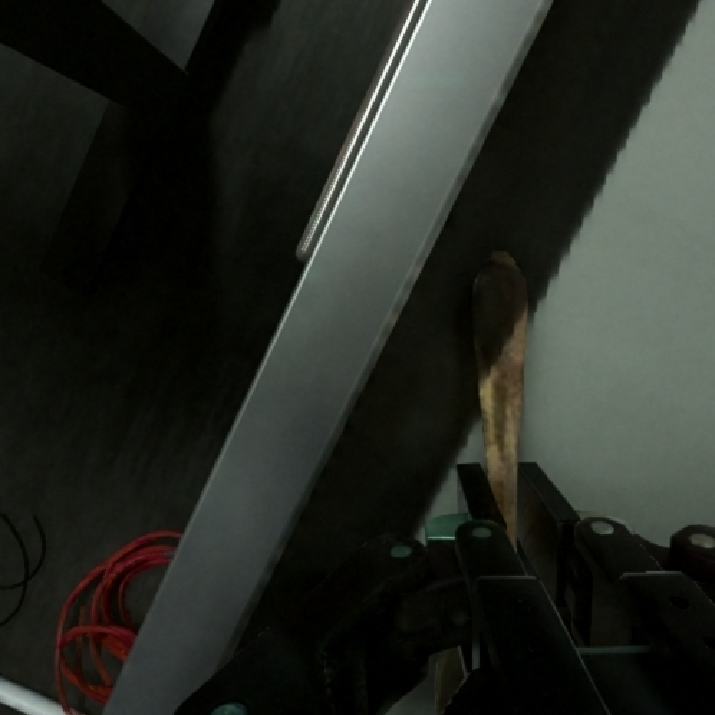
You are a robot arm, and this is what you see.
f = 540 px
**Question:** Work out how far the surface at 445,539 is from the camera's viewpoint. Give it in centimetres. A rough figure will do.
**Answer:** 13

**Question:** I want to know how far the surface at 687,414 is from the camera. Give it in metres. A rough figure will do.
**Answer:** 0.17

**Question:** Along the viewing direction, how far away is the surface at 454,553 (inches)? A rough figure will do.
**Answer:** 5

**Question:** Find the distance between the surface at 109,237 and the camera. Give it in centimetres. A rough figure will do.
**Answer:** 78

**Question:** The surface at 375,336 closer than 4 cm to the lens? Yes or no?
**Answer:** No.

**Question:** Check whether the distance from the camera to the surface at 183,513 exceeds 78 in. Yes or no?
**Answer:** No.

